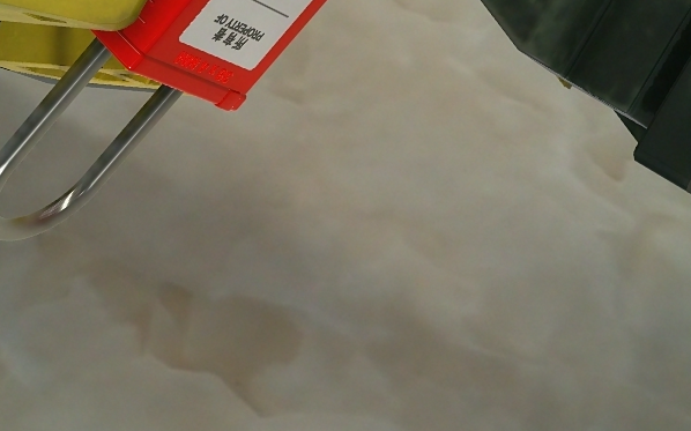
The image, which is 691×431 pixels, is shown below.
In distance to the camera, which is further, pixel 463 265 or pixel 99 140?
pixel 99 140

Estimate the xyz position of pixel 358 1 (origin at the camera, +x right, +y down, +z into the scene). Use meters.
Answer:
(0.004, -0.059, 0.496)

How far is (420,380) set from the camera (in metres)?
0.424

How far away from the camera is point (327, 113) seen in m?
0.473

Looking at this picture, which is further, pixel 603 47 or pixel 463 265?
pixel 463 265

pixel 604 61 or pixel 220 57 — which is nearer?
pixel 604 61

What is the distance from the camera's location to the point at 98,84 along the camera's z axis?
358mm

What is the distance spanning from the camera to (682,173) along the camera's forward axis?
0.232 meters

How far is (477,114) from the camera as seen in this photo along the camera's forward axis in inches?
18.52

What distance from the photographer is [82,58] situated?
29.1 cm

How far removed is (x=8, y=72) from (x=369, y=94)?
0.325ft

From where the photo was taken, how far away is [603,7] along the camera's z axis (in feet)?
0.791

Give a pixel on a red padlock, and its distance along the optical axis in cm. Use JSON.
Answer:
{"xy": [205, 13], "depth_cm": 28.7}

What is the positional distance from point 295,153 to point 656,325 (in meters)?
0.104

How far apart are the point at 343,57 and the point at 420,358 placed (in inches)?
3.83

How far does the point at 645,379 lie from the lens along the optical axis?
1.383 feet

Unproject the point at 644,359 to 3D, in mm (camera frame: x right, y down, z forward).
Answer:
(71, 34, 425)

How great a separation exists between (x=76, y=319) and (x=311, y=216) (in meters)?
0.064
